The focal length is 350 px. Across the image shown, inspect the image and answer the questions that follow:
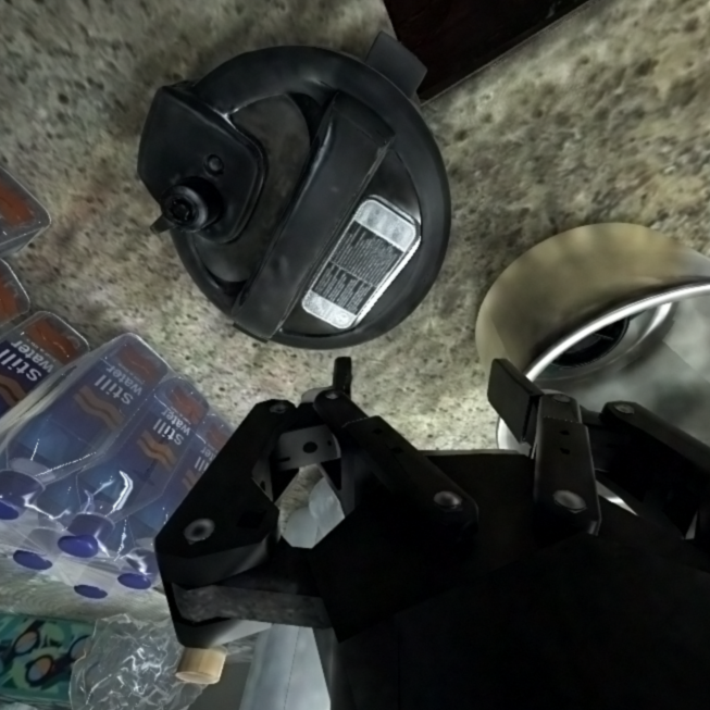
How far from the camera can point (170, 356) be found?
402 mm

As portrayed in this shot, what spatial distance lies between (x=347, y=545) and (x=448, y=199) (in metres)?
0.237

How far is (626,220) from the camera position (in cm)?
28.2

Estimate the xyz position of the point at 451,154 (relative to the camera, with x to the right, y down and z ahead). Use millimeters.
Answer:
(74, -153, 263)

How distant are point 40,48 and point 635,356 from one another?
553mm

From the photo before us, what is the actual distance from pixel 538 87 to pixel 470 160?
0.194ft

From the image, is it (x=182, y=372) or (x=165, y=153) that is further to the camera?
(x=182, y=372)

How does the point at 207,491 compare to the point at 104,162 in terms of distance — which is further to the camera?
the point at 104,162

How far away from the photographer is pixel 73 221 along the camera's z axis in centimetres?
31.5

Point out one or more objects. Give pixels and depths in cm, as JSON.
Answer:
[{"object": "water bottle", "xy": [21, 357], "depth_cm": 33.2}, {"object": "clear plastic bag", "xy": [129, 669], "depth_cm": 46.6}, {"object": "black cooker lid", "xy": [301, 226], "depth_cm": 20.4}]

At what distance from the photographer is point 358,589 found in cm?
6.3

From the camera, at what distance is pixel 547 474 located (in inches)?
3.16

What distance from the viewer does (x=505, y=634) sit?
38 mm

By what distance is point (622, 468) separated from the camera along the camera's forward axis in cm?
11.7

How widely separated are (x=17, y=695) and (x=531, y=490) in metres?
0.772

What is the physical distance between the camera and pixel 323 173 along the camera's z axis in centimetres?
19.6

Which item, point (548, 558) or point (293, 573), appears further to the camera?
point (293, 573)

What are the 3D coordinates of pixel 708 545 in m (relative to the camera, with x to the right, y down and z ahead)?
(0.077, 0.041, 0.077)
